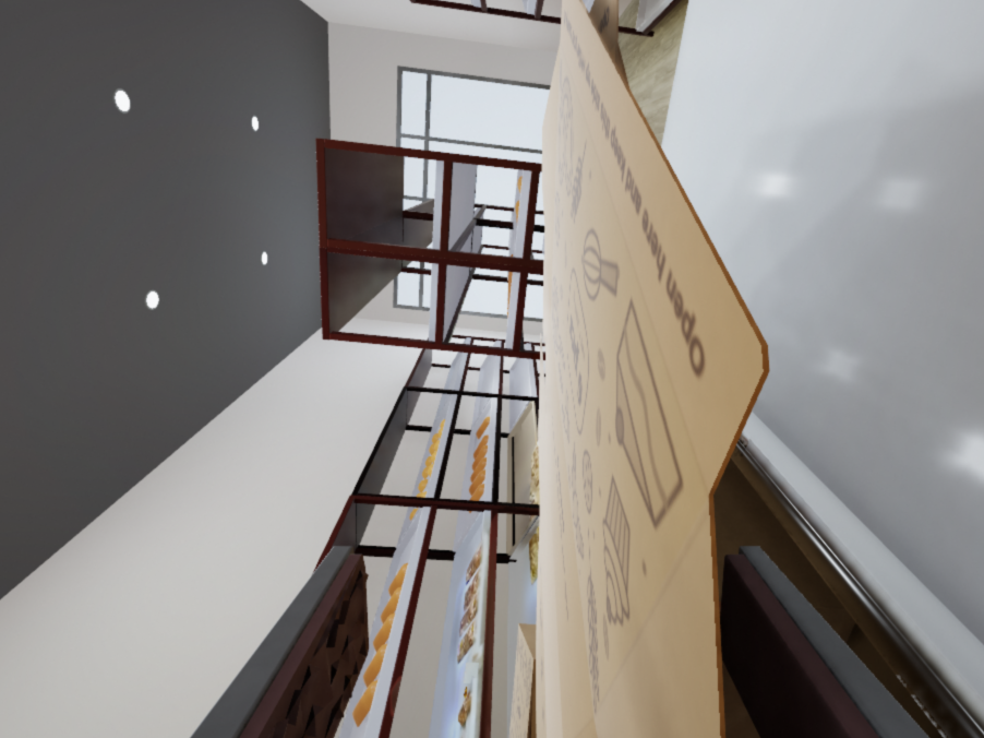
Question: Which gripper-frame move puts the fingers right at the unfolded cardboard box near 618,305 in centimetres?
Answer: 1.3 centimeters to the right, 5.1 centimeters up and 1.0 centimeters forward.

Question: How should I move — left/right, up/down — so the gripper aims at the point at 588,650 in centimetres?
Answer: 1.4 centimeters to the right and 5.1 centimeters down.

Question: Left/right offset of the point at 813,585 with respect to the end effector in centimetres?
Answer: 9.6 centimeters to the right.

